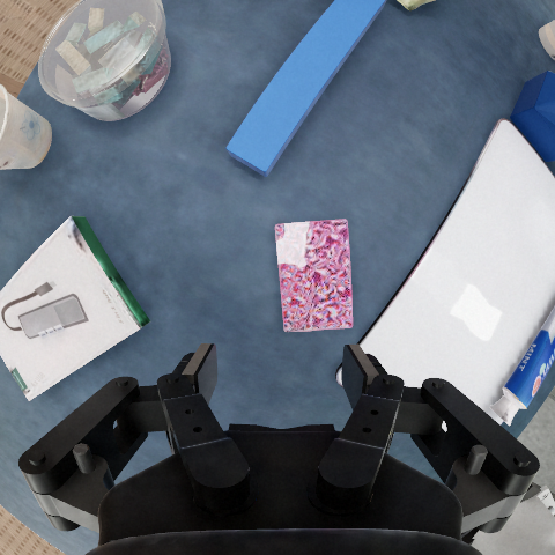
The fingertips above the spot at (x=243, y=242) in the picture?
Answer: no
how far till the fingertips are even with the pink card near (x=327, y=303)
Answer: 3.7 inches
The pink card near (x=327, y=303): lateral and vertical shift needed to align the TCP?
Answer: right by 1.5 inches; up by 0.3 inches
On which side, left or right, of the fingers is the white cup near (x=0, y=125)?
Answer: left
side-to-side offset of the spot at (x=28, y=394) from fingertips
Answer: left by 10.3 inches
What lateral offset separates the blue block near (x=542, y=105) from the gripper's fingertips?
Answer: right by 9.1 inches
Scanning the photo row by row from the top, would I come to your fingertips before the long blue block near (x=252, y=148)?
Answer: no
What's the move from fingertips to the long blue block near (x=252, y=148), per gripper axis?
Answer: left by 0.7 inches; up by 4.8 inches; forward by 2.9 inches
